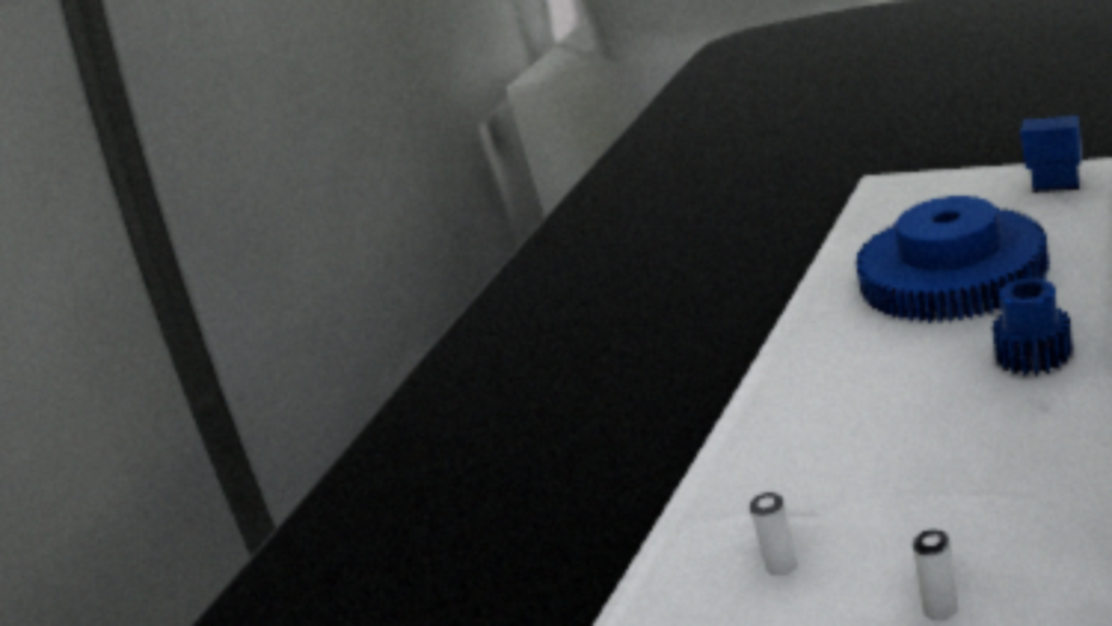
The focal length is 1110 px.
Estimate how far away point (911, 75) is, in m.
0.584
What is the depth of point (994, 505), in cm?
24.4
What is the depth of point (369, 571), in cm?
28.7
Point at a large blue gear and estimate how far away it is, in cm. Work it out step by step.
Location: (923, 268)
Edge pixels: (857, 272), (1046, 245)
Span in the image = sqrt((1046 - 857)^2 + (272 - 245)^2) = 191 px
True span ≈ 6.0 cm
Depth = focal length * true span / span in the image = 1110 * 6.0 / 191 = 34.9 cm
